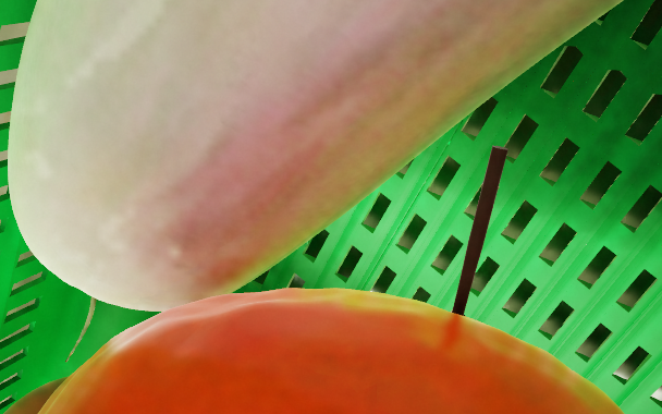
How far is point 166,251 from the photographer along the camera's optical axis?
0.299ft

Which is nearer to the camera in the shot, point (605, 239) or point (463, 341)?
point (463, 341)

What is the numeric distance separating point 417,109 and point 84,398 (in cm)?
4.0

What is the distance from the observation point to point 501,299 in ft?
0.431

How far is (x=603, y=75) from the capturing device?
0.363 ft

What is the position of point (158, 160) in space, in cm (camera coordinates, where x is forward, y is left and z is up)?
(8.2, 1.7, 0.5)

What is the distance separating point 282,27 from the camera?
0.228ft

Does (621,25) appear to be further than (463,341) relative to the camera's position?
Yes

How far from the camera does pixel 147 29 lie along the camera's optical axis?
0.076m

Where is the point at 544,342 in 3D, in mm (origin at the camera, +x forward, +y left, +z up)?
(132, -35, -22)

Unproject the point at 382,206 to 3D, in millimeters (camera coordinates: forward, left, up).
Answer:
(139, -9, 0)

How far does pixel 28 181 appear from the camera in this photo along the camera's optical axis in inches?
3.78

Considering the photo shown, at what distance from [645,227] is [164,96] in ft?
0.244

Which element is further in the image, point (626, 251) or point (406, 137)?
point (626, 251)

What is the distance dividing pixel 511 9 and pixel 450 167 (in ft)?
0.212

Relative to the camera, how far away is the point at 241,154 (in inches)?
3.12

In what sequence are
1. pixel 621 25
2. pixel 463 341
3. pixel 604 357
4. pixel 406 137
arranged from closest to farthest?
1. pixel 463 341
2. pixel 406 137
3. pixel 621 25
4. pixel 604 357

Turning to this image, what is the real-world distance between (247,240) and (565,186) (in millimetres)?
53

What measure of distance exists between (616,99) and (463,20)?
0.170ft

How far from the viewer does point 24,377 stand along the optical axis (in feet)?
0.550

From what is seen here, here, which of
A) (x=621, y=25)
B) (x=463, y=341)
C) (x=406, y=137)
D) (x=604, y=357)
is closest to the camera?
(x=463, y=341)

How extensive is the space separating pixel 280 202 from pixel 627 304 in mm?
71

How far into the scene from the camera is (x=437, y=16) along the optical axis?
0.067 meters
